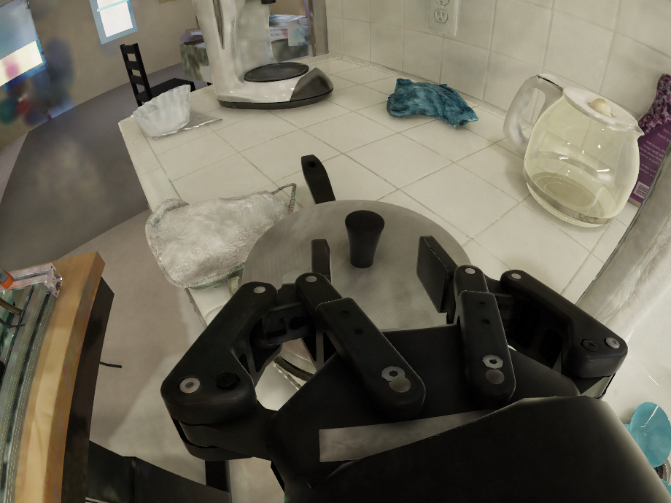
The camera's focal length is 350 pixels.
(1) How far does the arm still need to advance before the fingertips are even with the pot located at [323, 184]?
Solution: around 16.8 centimeters
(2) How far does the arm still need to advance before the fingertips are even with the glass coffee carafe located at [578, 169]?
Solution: around 13.7 centimeters
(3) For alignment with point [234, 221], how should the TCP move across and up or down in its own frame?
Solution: 11.0 centimeters left and 4.8 centimeters down
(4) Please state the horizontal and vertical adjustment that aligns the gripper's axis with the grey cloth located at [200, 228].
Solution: 14.3 centimeters left and 4.9 centimeters down
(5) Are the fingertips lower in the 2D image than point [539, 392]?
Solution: no
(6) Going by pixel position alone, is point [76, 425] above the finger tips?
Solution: no
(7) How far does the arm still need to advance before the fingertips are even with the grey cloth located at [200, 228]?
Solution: around 17.3 centimeters
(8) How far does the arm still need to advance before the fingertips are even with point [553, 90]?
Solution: around 21.5 centimeters
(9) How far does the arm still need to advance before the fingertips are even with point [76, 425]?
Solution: around 5.9 centimeters
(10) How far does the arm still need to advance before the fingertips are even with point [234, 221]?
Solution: around 18.9 centimeters
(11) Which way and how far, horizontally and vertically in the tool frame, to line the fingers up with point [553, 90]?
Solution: 26.9 centimeters right and 11.8 centimeters up
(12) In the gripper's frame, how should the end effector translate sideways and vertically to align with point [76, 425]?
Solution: 33.1 centimeters left and 25.8 centimeters down
